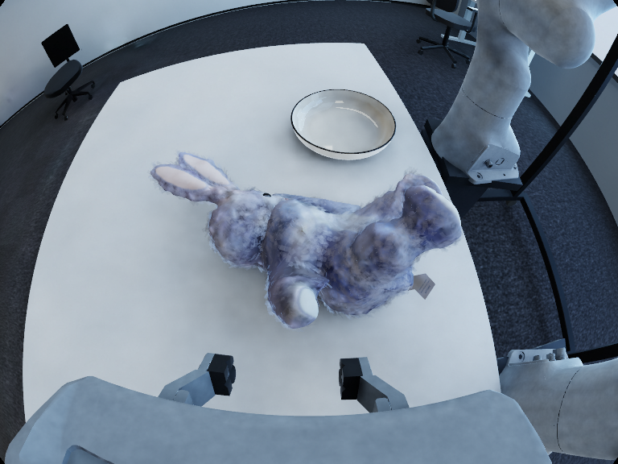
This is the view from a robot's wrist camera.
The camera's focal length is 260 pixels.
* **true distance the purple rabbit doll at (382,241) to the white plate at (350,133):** 0.297m
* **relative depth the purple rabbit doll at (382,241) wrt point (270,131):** -0.250m
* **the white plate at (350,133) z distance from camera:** 0.435m
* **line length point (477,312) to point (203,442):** 0.355m
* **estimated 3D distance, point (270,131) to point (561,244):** 1.838m
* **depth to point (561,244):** 1.136m
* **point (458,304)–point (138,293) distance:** 0.441m
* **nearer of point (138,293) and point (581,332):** point (138,293)
